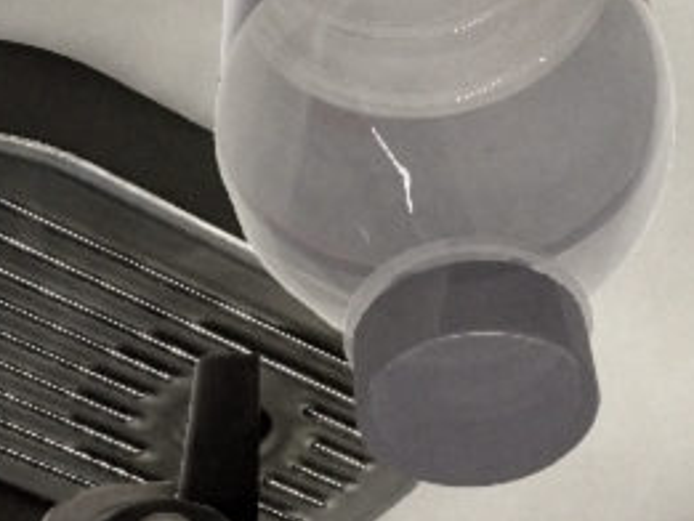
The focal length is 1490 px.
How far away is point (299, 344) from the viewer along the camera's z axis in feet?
1.286

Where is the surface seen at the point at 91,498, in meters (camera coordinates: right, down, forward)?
(-0.023, 0.021, 0.134)

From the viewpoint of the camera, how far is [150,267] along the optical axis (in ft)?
1.220

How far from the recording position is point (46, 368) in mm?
397

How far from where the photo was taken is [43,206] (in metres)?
0.357

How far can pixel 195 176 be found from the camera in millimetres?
373

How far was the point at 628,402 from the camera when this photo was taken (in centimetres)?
47.6

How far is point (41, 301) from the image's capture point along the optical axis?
379 millimetres

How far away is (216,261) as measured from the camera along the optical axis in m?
0.372

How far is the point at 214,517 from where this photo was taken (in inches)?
4.80
